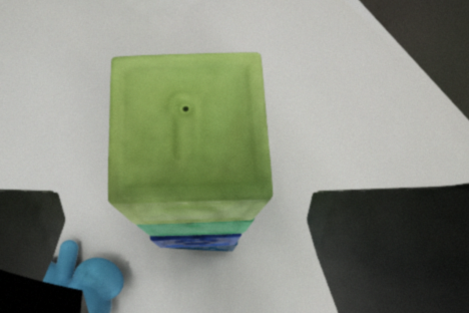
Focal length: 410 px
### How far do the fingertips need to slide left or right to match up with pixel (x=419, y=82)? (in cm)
20.5 cm right

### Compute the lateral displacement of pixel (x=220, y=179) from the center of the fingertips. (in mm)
11 mm right

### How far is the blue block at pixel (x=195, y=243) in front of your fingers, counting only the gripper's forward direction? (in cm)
9.2 cm

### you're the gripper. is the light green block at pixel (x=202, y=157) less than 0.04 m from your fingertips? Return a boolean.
true

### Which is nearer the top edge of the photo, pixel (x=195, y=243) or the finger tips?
the finger tips

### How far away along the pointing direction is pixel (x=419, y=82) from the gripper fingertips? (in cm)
25.1 cm

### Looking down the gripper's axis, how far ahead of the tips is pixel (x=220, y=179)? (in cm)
1.5 cm

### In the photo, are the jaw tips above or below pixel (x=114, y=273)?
above

